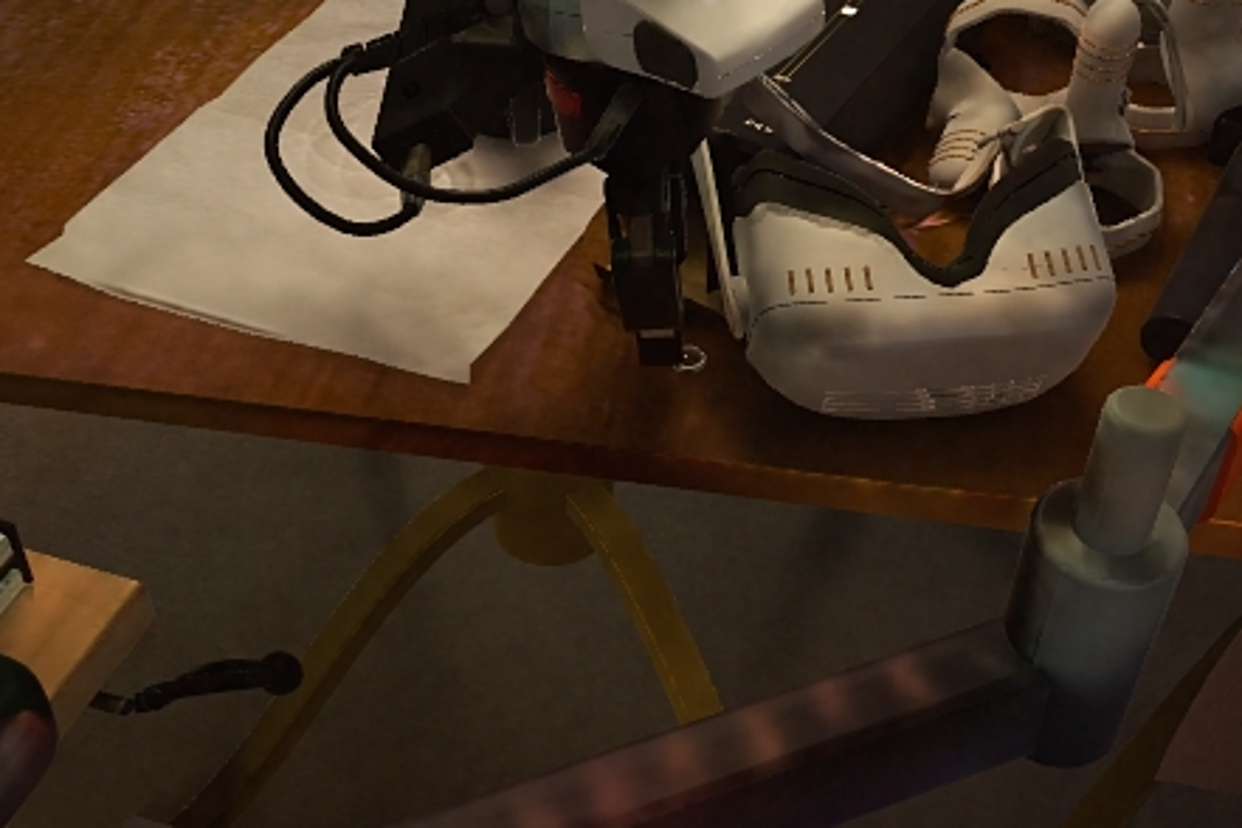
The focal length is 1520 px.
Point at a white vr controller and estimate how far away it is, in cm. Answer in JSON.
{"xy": [1116, 26], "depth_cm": 78.0}
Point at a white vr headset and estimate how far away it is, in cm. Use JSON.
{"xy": [857, 302], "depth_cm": 67.0}
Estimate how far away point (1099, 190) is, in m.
0.878
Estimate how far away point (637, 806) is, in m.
0.265
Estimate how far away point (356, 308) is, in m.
0.809
